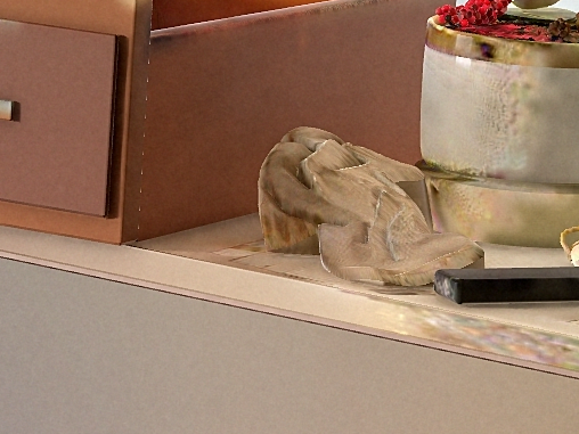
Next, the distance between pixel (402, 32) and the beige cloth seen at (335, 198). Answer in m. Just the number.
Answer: 0.29
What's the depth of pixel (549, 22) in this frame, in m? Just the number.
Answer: 2.80
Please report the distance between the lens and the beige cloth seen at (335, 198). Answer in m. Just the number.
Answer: 2.69
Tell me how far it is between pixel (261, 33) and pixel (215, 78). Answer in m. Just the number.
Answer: 0.06
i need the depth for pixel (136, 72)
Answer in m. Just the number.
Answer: 2.66
